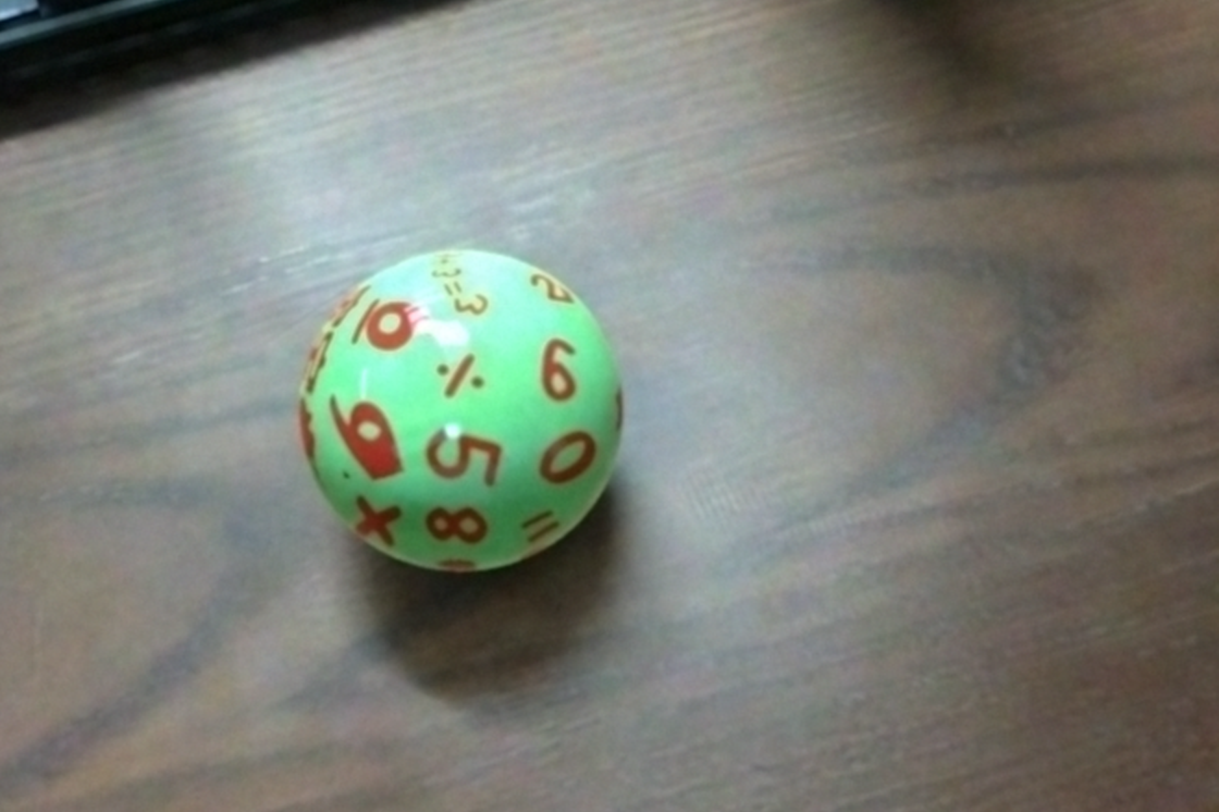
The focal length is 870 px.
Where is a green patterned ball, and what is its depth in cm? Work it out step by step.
Position in the image: (489, 365)
Opposite edges: (300, 411), (622, 411)
Span in pixels = 622 - 300 = 322 px
Physical span: about 6.1 cm
Distance from the camera = focal length * physical span / span in pixels = 870 * 6.1 / 322 = 16.5 cm
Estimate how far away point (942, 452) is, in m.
0.205
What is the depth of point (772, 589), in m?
0.193
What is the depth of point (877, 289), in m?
0.226
